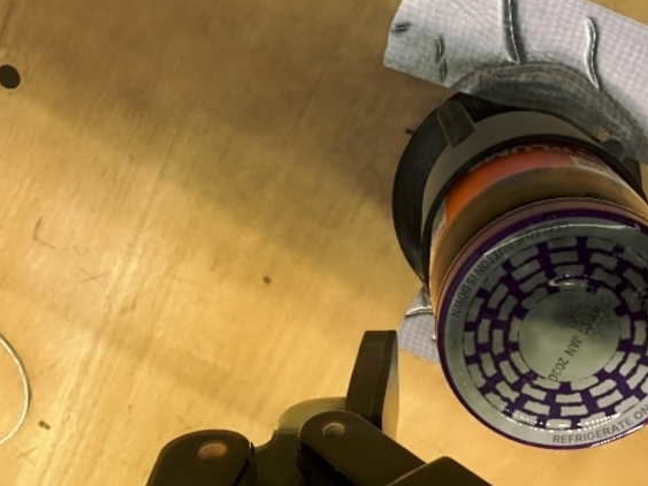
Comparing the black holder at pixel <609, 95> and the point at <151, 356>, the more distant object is the point at <151, 356>.
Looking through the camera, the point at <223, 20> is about 293mm away.
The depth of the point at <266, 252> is 319mm.
